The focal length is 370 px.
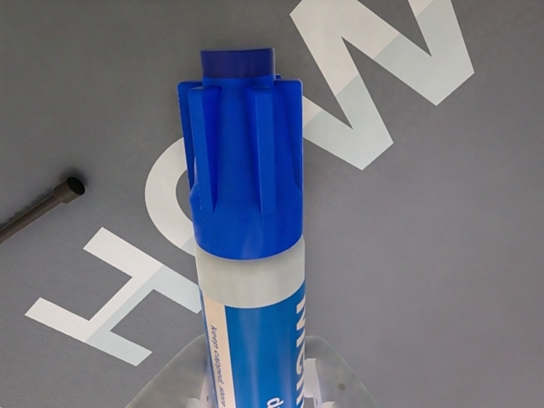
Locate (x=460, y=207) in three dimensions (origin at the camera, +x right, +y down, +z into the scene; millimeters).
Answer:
(54, 1, 105)

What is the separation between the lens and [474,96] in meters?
0.088

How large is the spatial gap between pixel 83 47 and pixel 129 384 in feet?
0.377

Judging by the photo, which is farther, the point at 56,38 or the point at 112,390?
the point at 112,390

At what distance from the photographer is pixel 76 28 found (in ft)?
0.245

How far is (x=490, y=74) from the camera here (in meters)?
0.086

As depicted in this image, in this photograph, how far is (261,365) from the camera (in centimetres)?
6.2

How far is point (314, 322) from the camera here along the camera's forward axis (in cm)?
12.5

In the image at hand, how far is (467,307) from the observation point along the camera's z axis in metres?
0.126

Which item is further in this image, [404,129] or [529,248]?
[529,248]

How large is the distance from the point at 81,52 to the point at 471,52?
0.281 ft

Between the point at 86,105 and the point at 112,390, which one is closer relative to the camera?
the point at 86,105

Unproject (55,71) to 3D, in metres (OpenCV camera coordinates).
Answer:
(-0.047, -0.028, 0.079)

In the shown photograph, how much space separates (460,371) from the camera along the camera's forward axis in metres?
0.145

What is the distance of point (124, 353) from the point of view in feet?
0.411

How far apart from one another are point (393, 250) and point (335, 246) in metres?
0.018

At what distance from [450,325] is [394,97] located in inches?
3.49
